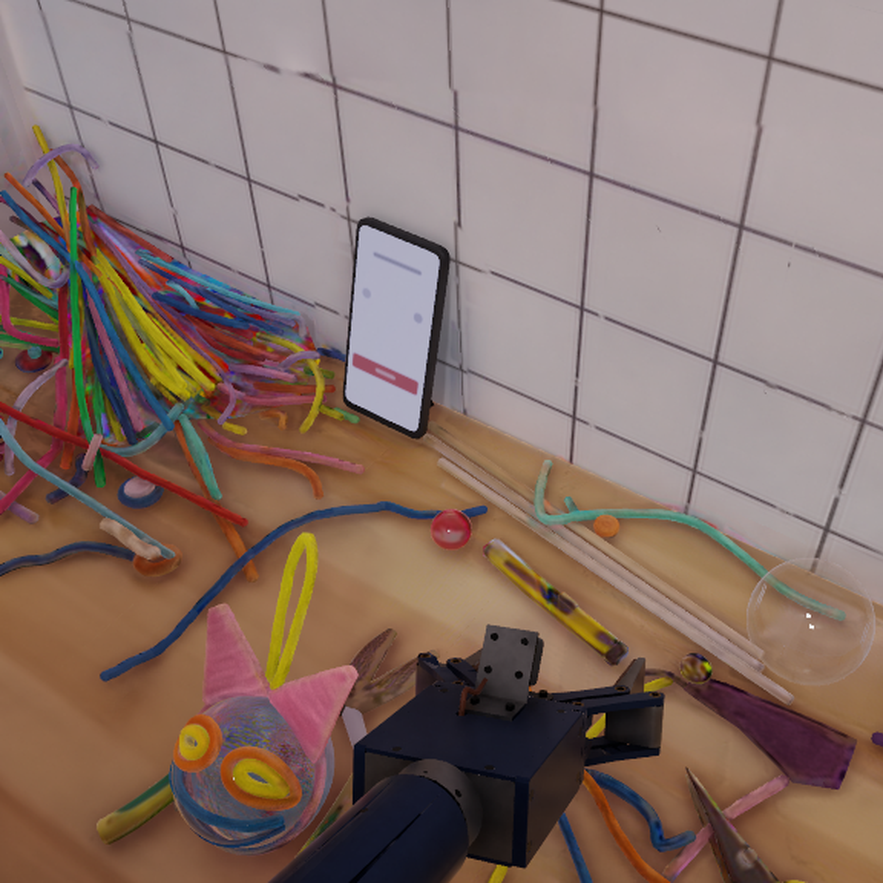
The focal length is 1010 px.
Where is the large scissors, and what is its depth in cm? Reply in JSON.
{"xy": [738, 850], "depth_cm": 56.5}
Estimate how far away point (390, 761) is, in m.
0.43
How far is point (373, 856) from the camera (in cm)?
35.0
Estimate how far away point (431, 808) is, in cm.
38.7
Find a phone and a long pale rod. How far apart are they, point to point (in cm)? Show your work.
Phone: pixel (416, 278), depth ≈ 73.0 cm
Long pale rod: pixel (669, 604), depth ≈ 68.5 cm
Gap in the image plane ≈ 29.1 cm
Depth gap = 73.0 - 68.5 = 4.5 cm
Distance = sqrt(gap in the image plane^2 + depth gap^2) = sqrt(29.1^2 + 4.5^2) = 29.4 cm
